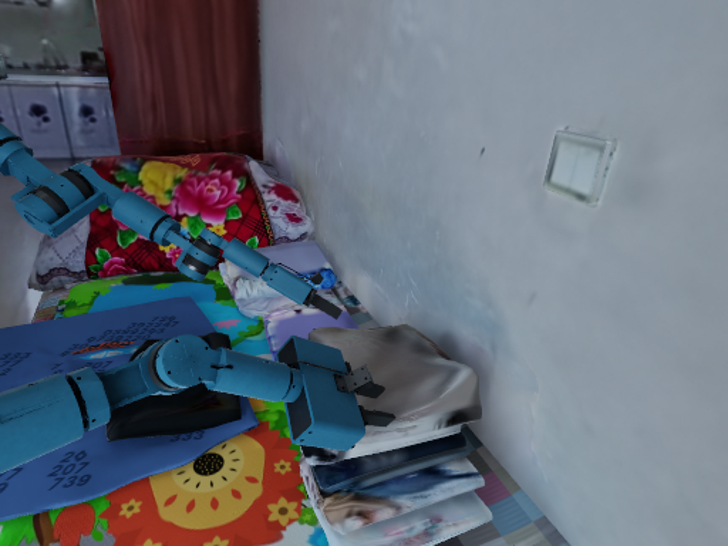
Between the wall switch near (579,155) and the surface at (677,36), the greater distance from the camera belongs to the wall switch near (579,155).
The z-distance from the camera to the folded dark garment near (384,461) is 747 millimetres.
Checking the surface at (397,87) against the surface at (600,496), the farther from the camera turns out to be the surface at (397,87).
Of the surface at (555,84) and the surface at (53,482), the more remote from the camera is the surface at (53,482).
